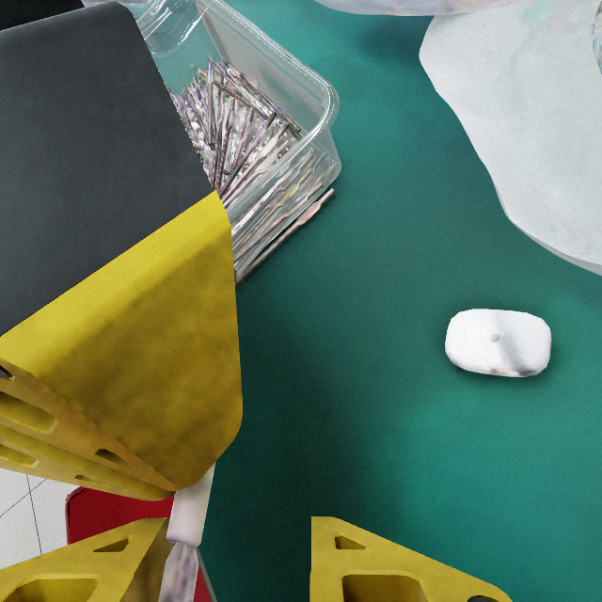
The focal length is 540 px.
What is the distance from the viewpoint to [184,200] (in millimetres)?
72

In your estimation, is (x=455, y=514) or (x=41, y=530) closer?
(x=455, y=514)

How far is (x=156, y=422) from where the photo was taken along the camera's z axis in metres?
0.07

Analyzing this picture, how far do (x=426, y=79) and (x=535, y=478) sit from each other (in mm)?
187

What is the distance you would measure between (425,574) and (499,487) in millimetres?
115

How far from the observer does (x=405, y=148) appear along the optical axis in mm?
248

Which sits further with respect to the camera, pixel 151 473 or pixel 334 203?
pixel 334 203

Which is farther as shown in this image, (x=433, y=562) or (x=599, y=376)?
(x=599, y=376)

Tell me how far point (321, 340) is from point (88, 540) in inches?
5.93

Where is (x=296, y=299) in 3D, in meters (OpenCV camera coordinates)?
(-0.002, -0.001, 0.242)

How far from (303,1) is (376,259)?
0.20m

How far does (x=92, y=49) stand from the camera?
7.3 cm

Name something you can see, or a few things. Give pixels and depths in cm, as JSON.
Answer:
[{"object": "white rounded block", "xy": [472, 350], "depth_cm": 18.5}]

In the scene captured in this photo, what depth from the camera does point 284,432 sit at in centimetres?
21.8

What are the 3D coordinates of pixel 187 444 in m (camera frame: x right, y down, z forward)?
(-0.016, 0.020, 0.076)

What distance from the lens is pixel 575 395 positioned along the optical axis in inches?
6.92

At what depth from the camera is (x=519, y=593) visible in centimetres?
16.1

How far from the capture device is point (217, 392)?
79 millimetres
